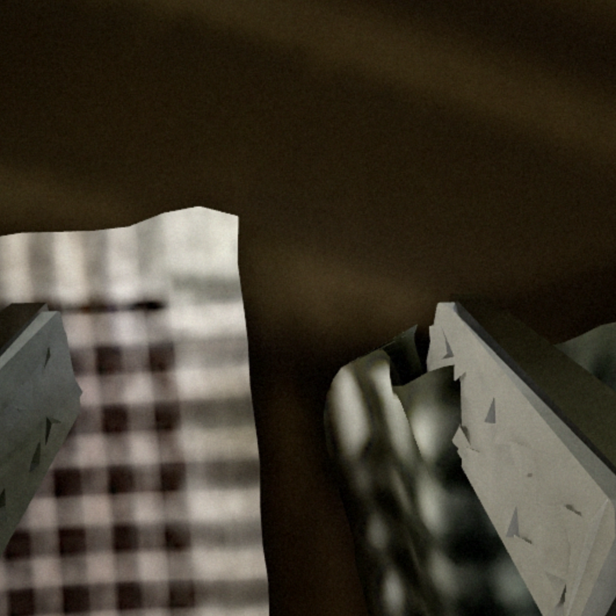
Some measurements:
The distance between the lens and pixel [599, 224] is ten centimetres.
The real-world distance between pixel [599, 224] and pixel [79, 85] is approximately nine centimetres.
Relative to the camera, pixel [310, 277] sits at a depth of nine centimetres.
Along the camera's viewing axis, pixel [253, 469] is eight centimetres out.
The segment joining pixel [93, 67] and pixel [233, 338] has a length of five centimetres.
